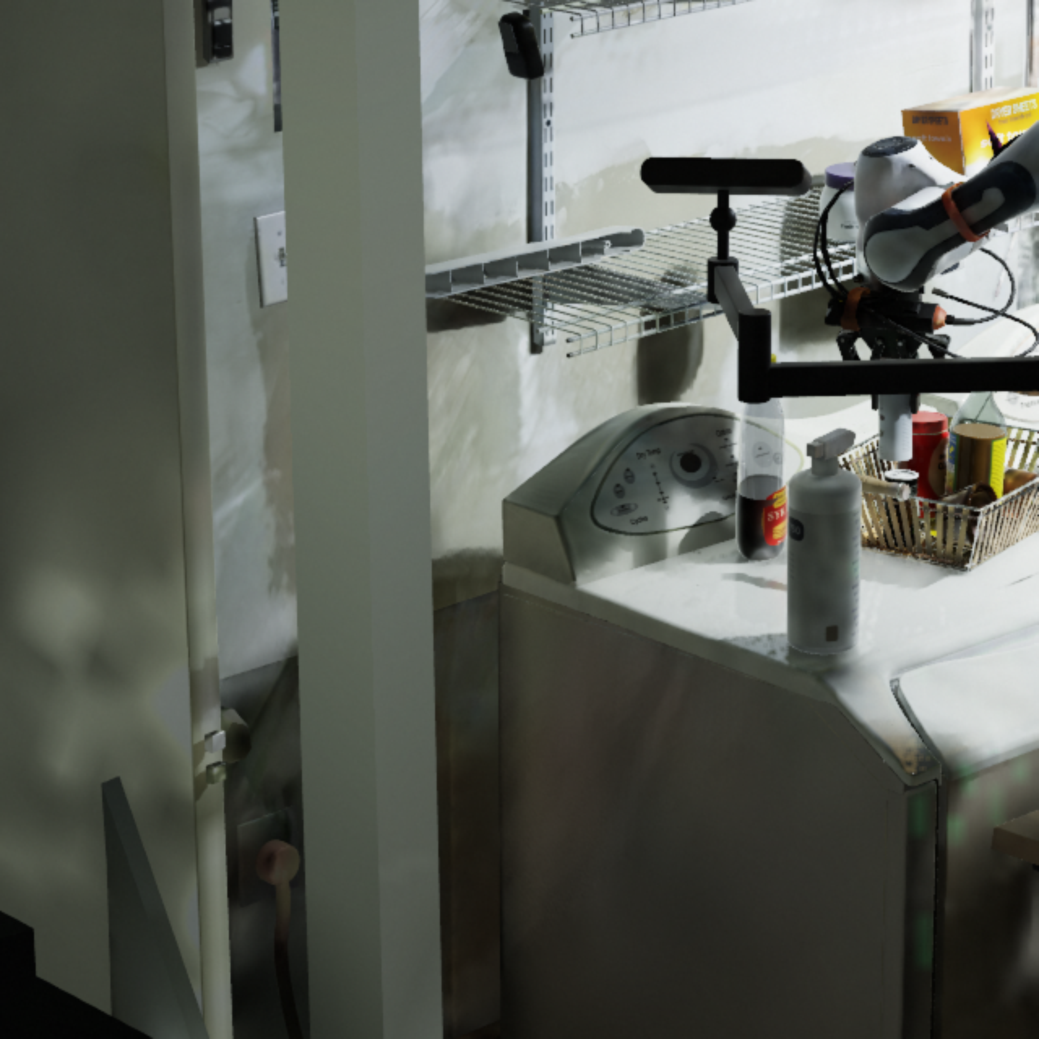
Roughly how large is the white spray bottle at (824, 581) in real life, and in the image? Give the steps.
True span: about 20.6 cm
Edges: (824, 476), (824, 654)
Span in pixels = 654 - 476 = 178 px
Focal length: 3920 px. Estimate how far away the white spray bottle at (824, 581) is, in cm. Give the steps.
Depth = focal length * true span / span in pixels = 3920 * 20.6 / 178 = 453.7 cm
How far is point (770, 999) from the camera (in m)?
4.564
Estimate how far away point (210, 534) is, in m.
3.642
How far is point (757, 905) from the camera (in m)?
4.547
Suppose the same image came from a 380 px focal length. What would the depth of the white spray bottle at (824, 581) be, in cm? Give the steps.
Depth = focal length * true span / span in pixels = 380 * 20.6 / 178 = 44.0 cm
